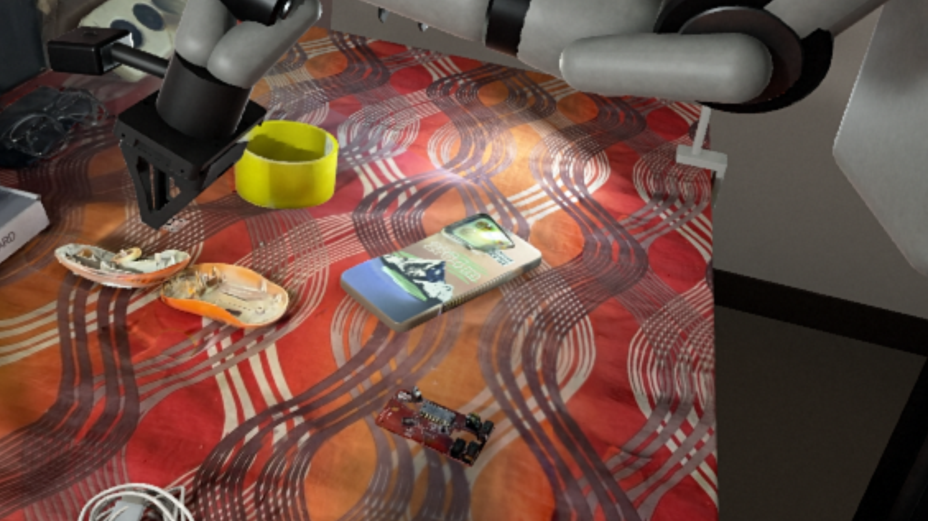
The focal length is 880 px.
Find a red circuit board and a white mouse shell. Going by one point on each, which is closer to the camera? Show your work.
Red circuit board: at (425, 426), depth ≈ 58.3 cm
White mouse shell: at (129, 276), depth ≈ 65.6 cm
Compare the depths: 58.3 < 65.6
Closer: red circuit board
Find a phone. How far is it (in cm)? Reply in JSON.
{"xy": [468, 257], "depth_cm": 75.2}
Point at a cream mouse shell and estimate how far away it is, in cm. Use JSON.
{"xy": [242, 296], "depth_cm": 68.5}
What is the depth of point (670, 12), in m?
0.444
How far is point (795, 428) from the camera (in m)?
1.710
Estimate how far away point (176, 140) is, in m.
0.578
